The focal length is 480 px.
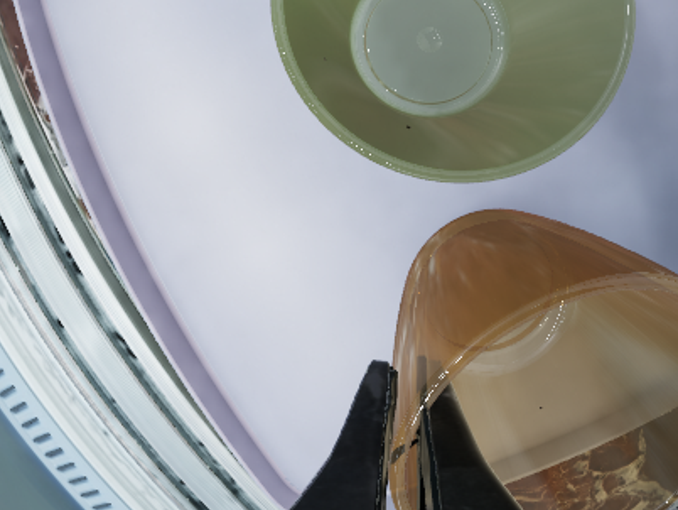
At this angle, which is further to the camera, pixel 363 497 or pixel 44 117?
pixel 44 117

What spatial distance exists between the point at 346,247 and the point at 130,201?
89 millimetres

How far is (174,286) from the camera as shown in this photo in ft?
0.628

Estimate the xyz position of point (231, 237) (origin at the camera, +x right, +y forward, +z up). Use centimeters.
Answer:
(-4.1, 18.2, 0.6)

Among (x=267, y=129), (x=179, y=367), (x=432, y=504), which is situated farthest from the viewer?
(x=179, y=367)

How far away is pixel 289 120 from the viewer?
0.166 m

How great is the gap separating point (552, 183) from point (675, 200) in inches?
2.24

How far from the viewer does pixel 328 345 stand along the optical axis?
0.193 m

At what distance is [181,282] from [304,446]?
9.2 centimetres

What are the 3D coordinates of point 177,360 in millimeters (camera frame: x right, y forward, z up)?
(-67, 190, -44)

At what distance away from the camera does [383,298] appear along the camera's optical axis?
184mm

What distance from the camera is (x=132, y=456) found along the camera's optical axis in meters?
0.228

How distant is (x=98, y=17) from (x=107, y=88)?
1.15 inches

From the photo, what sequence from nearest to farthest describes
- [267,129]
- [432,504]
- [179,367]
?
1. [432,504]
2. [267,129]
3. [179,367]

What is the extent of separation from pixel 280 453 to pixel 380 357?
72mm

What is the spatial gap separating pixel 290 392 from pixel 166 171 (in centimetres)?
10.4

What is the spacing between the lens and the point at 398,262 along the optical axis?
0.179 m

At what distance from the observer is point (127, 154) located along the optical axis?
0.176 metres

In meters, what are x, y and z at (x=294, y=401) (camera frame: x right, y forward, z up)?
(-0.020, 0.203, -0.063)

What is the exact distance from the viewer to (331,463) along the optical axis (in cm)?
7.0

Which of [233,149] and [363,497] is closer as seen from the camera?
[363,497]

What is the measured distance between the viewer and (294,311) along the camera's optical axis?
0.189 meters

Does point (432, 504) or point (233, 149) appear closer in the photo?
point (432, 504)
